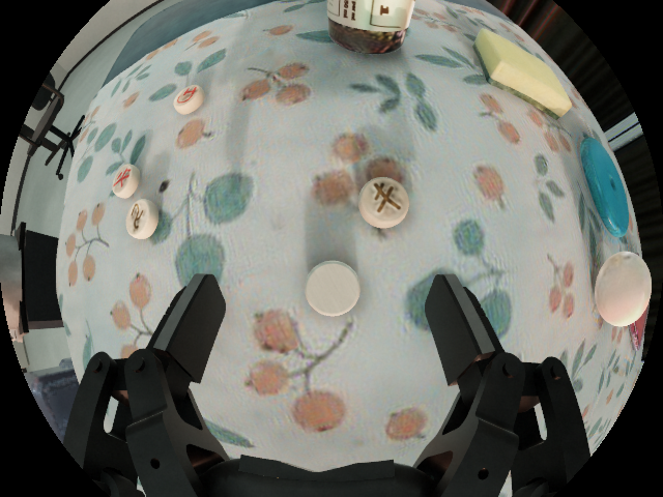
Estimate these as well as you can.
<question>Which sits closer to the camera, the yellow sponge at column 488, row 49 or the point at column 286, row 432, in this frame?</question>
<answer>the point at column 286, row 432</answer>
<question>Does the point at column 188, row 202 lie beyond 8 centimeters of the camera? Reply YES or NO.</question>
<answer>YES</answer>
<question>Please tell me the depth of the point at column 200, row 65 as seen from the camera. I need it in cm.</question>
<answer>approx. 13.3 centimeters</answer>
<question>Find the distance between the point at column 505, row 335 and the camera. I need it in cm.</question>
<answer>approx. 10.1 centimeters</answer>
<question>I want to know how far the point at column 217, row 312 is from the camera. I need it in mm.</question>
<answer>approx. 81 millimeters</answer>
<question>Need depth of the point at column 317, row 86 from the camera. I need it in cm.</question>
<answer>approx. 12.5 centimeters</answer>
